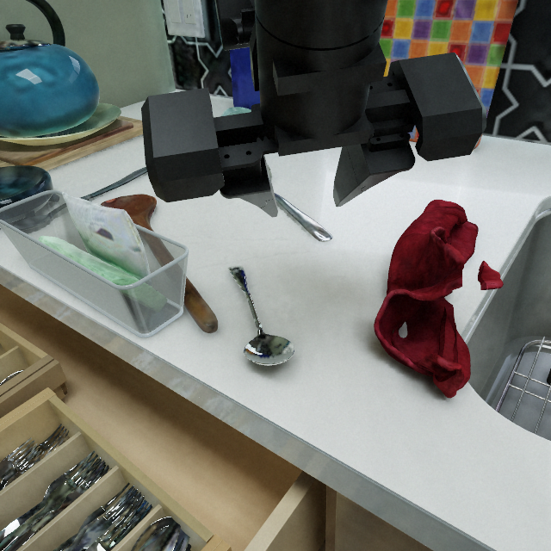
How much extra depth does the sink rack at (503,397) have over the red cloth at (426,317)?
A) 21 centimetres
B) 14 centimetres
C) 6 centimetres
D) 9 centimetres
Answer: A) 21 centimetres
How much extra depth does the wooden board at (117,139) have over the point at (310,294)?
A) 26 centimetres
B) 38 centimetres
Answer: B) 38 centimetres
How much extra depth does the point at (135,59) have over the silver spoon at (269,355)?
A) 33 centimetres
B) 65 centimetres
Answer: B) 65 centimetres
I want to know how far the blue kettle at (27,77) is from the silver spoon at (269,355).
A) 61 centimetres
B) 21 centimetres
C) 36 centimetres
D) 13 centimetres
Answer: A) 61 centimetres
Say the depth of the blue kettle at (27,77).
A) 152 centimetres
B) 327 centimetres
C) 70 centimetres
D) 707 centimetres
Answer: C) 70 centimetres
